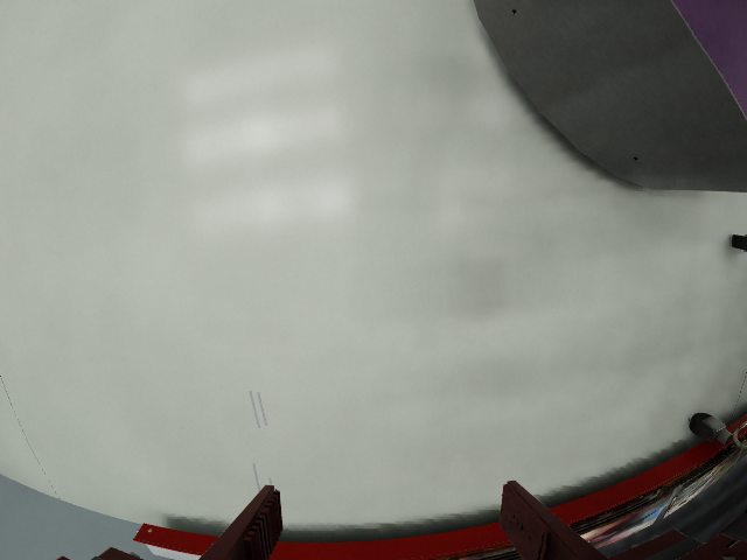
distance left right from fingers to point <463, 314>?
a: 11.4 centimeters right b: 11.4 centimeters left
a
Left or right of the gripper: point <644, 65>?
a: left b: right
b
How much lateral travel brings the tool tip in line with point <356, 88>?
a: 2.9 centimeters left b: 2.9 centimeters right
a
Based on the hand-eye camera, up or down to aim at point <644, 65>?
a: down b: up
b
